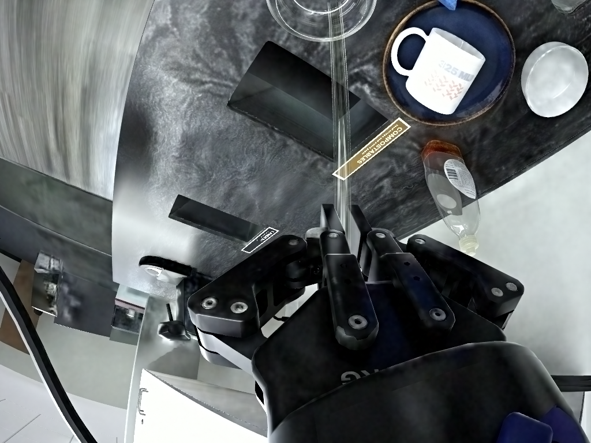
Q1. how much further forward from fingertips to the clear bottle at <441, 173>
Use a full sentence.
A1. The axial distance from the jaws to the clear bottle at <441, 173> is 0.256 meters.

Q2. How far is it from the fingertips to the white mug at <448, 79>? Use a full sentence.
A2. From the fingertips, the distance to the white mug at <448, 79> comes to 0.265 meters.

Q3. Does the clear bottle at <441, 173> sit on the left-hand side of the gripper in this picture?
A3. No

